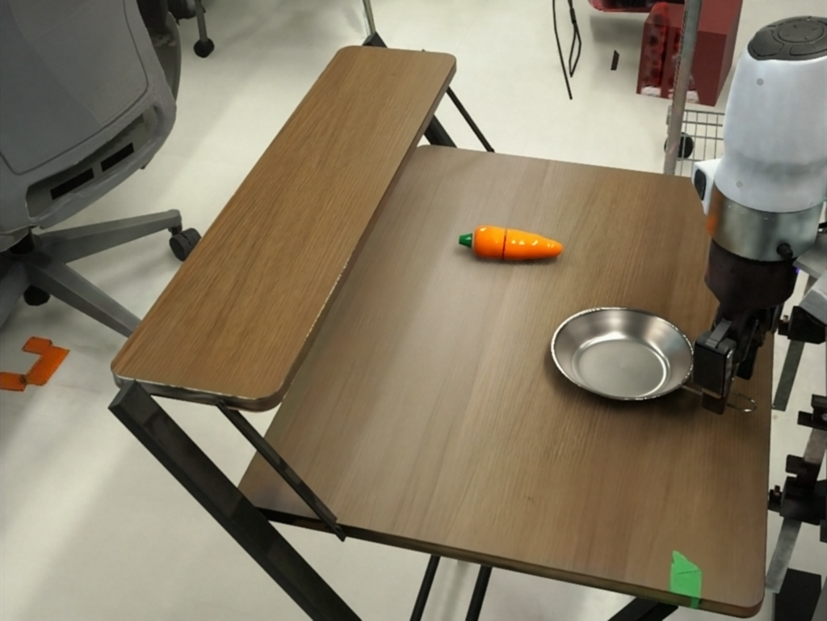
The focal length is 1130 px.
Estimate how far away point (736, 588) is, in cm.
89.9
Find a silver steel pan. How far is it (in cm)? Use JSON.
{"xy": [610, 356], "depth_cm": 111.9}
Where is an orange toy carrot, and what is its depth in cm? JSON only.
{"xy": [491, 243], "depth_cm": 122.9}
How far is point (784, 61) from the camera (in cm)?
80.8
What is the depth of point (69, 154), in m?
1.86
